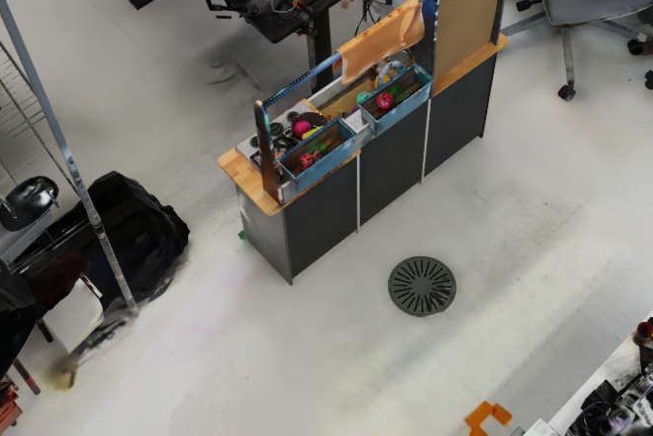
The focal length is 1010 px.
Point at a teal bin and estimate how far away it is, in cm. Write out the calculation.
Position in the image: (413, 77)
Edge pixels: (362, 123), (428, 74)
Apparent size = √((428 - 362)² + (123 - 74)²) = 82 px
True size ≈ 27.6 cm
Distance = focal length · true size / apparent size = 1010 · 27.6 / 82 = 340.0 cm
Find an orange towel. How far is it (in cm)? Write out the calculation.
Position in the image: (353, 55)
Edge pixels: (342, 70), (422, 13)
Apparent size = √((422 - 342)² + (70 - 13)²) = 98 px
True size ≈ 32.0 cm
Distance = focal length · true size / apparent size = 1010 · 32.0 / 98 = 329.8 cm
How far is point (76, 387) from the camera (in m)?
3.595
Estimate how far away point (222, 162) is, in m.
3.413
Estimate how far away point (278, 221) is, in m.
3.418
